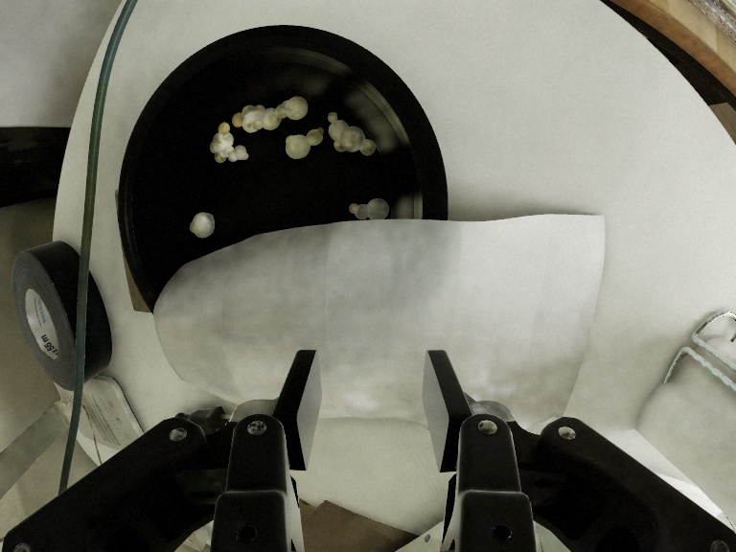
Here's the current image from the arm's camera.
Depth to the dark green cord located at x=105, y=75, please. (in centimeters) Digits only. Answer: 14.6
How far from the camera would you say the point at x=300, y=376 is in centimeters? Digits only. Answer: 9.0
how far past the point at x=303, y=517 is the point at x=9, y=218, depth-wise
(in centimeters) Digits only. Answer: 36.7
how far the dark green cord located at x=105, y=75 from the point at x=353, y=322
(in centimeters) Digits only. Answer: 24.4
